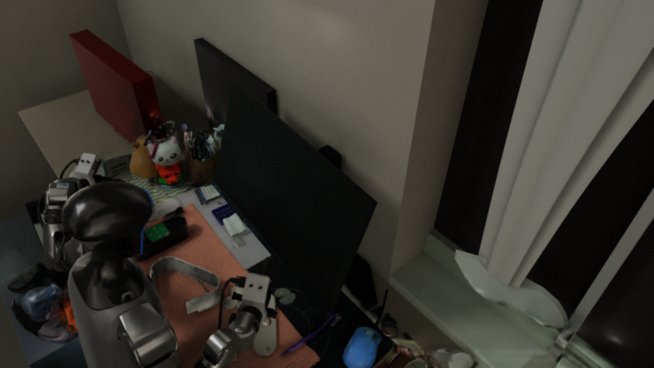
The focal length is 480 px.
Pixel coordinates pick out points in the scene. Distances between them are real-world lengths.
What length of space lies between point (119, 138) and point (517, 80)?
1454mm

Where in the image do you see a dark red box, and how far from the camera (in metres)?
(117,103), 1.673 metres

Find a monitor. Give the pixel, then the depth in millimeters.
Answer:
(290, 225), 1147 millimeters

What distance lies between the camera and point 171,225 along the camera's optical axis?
1405mm

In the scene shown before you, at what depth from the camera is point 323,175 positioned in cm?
103.2

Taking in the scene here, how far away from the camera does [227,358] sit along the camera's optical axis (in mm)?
904

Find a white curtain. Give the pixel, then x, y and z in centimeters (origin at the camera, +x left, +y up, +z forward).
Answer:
[536, 179], at (-36.6, 0.8, 83.2)

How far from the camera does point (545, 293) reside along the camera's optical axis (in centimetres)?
96.7

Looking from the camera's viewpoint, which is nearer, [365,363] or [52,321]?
[365,363]

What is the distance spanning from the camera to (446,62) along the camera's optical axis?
3.058 ft

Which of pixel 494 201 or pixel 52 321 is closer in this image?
pixel 494 201

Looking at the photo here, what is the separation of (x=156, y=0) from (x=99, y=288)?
132.1cm

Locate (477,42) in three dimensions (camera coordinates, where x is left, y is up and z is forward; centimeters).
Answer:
(-30.6, 28.8, 96.7)

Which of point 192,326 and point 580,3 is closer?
point 580,3

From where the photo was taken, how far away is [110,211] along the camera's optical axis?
2.529 feet

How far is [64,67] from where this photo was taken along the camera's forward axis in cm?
219.8

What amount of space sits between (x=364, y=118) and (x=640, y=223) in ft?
1.898

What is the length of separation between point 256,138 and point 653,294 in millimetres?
915

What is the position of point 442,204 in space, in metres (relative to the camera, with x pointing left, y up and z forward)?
(-0.309, -0.054, 1.265)

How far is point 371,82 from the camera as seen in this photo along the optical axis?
102.7cm
